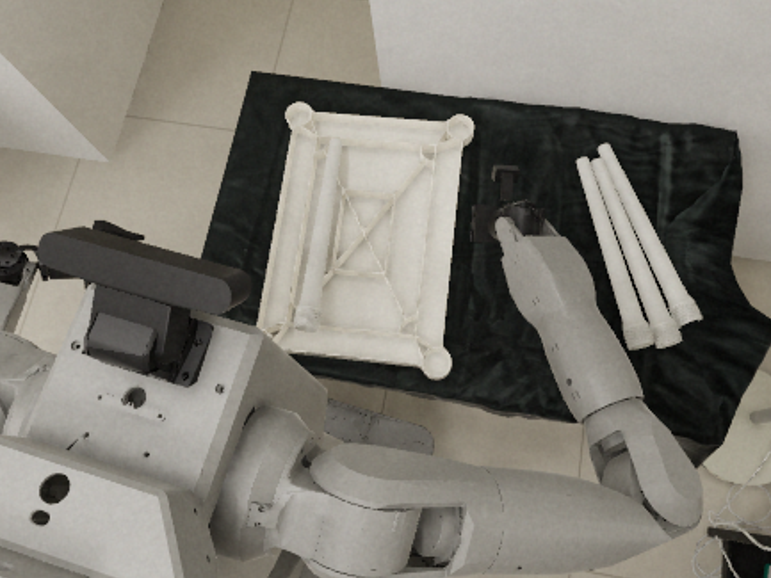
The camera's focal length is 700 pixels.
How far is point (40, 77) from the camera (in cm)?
199.5
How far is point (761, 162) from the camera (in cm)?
165.5
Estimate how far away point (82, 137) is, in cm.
226.6
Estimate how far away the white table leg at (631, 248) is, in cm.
147.6
